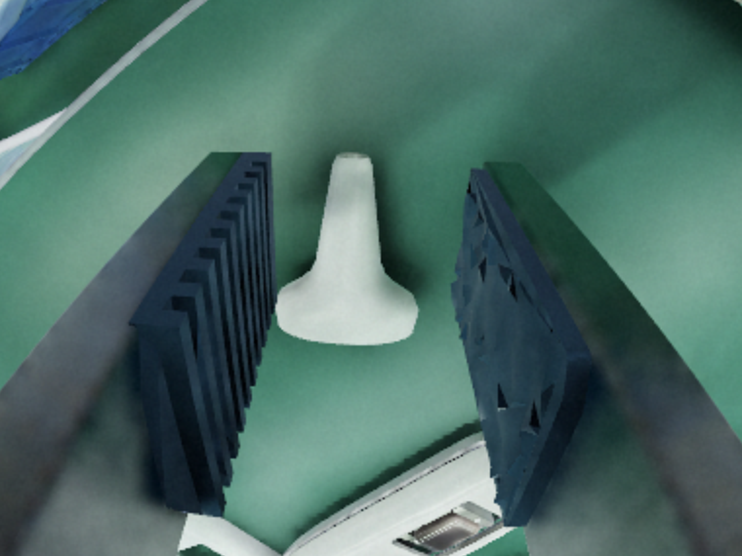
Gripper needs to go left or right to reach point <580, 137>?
Right.
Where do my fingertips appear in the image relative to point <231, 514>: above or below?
Above.
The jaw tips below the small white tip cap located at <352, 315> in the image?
No.
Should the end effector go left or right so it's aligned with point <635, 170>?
Right.
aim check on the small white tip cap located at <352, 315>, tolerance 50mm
Yes.
